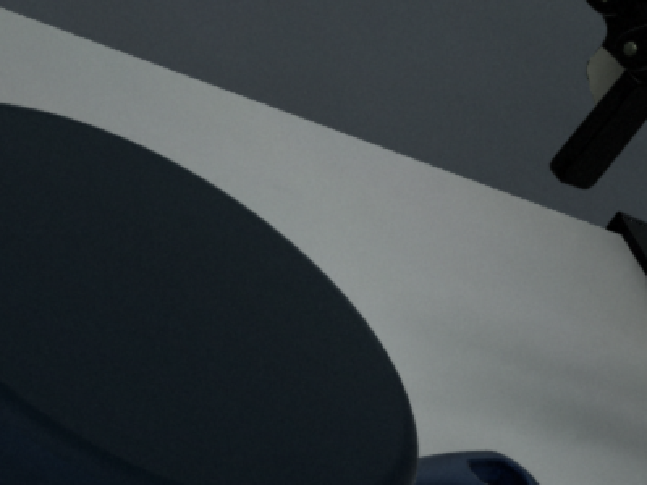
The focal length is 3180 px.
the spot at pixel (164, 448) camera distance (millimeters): 720
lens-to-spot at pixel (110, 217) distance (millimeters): 793
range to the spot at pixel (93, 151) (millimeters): 816
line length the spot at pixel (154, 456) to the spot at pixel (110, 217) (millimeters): 96
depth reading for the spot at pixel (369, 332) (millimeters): 817
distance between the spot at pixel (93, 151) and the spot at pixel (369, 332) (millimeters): 85
